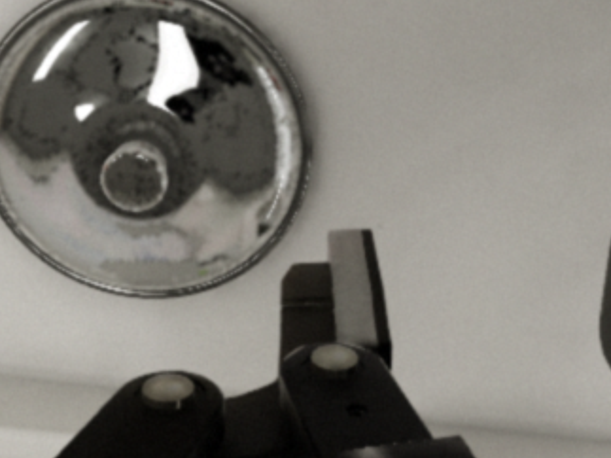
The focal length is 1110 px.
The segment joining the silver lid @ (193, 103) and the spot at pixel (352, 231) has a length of 5.4 inches.
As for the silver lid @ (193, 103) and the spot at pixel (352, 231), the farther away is the silver lid @ (193, 103).
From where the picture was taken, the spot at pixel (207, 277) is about 12.5 inches away.
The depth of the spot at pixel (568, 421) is 13.7 inches.
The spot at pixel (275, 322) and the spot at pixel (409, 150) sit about 2.6 inches from each other.
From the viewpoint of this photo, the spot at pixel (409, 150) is 12.1 inches away.
